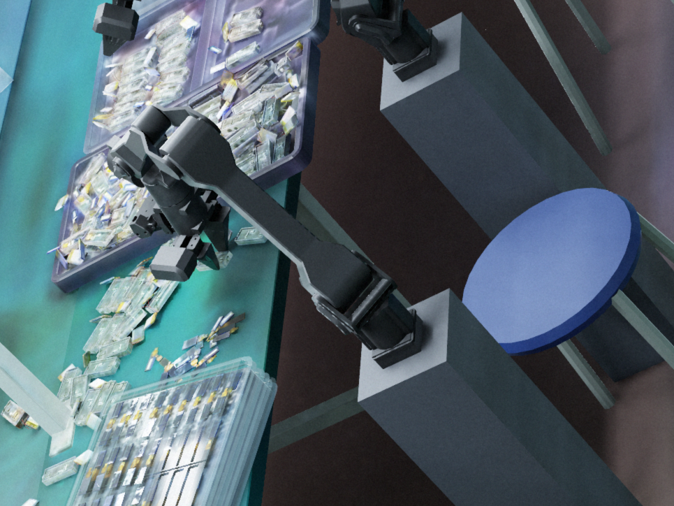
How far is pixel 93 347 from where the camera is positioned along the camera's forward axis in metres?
4.22

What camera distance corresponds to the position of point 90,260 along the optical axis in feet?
14.32

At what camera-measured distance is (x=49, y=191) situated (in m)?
4.67

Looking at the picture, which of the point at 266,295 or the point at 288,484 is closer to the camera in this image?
the point at 266,295

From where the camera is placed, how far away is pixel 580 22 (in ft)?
16.85

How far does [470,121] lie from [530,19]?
2.194 feet

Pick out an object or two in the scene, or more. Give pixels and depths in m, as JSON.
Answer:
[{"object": "clear case", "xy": [167, 291], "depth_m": 4.198}]

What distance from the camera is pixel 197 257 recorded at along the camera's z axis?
402.7 cm

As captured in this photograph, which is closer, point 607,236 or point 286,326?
point 607,236

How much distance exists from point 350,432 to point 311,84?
2.583 feet

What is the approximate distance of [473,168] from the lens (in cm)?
426.7

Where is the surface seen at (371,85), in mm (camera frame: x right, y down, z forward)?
(67, -328, 5620)

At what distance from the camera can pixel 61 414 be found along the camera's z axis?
4133 millimetres

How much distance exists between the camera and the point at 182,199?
13.065 feet

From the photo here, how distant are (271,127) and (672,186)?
2.704ft

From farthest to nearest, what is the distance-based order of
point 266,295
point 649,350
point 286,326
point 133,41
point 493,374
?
point 286,326 → point 133,41 → point 649,350 → point 266,295 → point 493,374

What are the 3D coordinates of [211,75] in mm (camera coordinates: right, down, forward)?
(-200, -283, 4557)

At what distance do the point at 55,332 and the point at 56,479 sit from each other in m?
0.36
